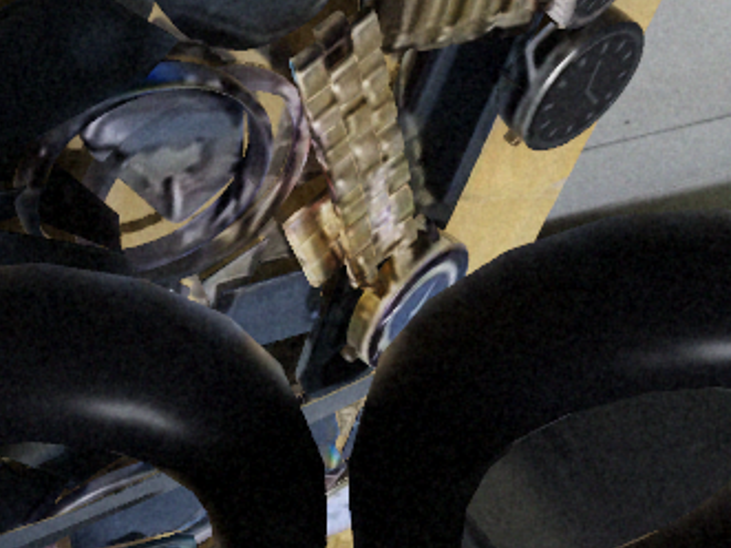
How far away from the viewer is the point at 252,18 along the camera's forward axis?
0.668 ft

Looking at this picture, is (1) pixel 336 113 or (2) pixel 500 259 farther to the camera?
(1) pixel 336 113

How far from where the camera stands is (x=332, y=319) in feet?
0.969

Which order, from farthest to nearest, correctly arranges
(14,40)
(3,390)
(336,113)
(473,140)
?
(473,140) → (336,113) → (14,40) → (3,390)

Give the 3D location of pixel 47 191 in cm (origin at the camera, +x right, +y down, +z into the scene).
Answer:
(-5.6, -1.5, 20.4)

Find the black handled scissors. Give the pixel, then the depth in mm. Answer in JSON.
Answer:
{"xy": [422, 456], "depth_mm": 57}

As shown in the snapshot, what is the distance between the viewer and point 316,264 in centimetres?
26.6

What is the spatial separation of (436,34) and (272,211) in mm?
53

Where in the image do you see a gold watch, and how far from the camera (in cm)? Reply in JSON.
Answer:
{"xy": [338, 111], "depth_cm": 22.4}

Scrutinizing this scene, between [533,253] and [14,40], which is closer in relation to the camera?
[533,253]

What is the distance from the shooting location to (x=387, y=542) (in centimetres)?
6.6

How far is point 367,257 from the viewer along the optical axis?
0.854ft

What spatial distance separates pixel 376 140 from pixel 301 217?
0.025 metres

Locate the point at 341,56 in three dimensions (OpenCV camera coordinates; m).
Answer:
(-0.005, -0.039, 0.215)

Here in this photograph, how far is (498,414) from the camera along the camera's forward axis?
53 millimetres

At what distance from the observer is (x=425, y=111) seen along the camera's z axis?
250 mm

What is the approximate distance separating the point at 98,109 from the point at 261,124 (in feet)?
0.111

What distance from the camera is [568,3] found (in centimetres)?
22.2

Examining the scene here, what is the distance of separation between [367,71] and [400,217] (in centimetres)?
4.6
